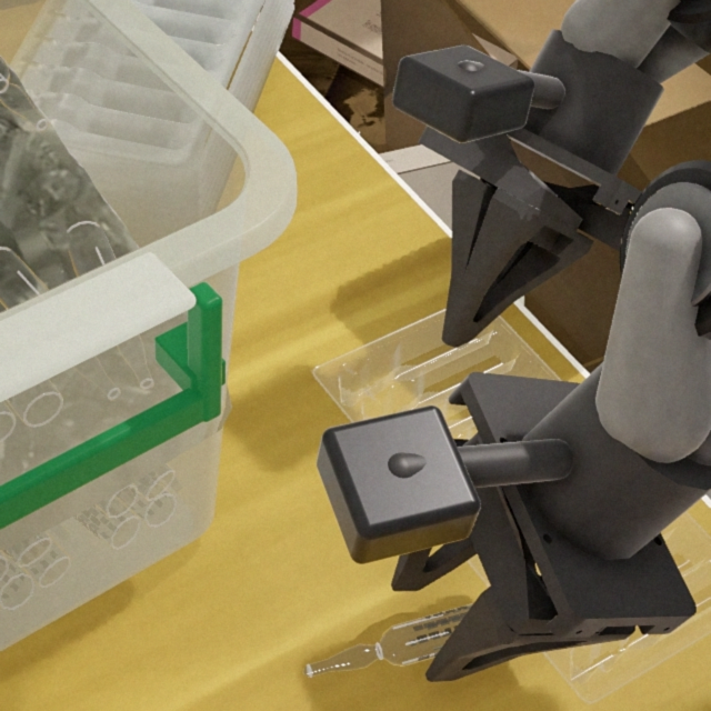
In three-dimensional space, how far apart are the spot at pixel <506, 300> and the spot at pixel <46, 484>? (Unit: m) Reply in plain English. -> Straight-line distance, the spot at pixel <506, 300> to the spot at pixel <46, 484>: 0.293 meters.
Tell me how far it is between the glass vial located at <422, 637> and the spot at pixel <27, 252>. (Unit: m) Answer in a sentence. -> The direct distance between the glass vial located at <422, 637> and the spot at pixel <27, 252> works out to 0.214 meters.
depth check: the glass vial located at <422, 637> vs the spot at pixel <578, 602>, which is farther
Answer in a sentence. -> Of the glass vial located at <422, 637> and the spot at pixel <578, 602>, the one with the larger depth is the glass vial located at <422, 637>.
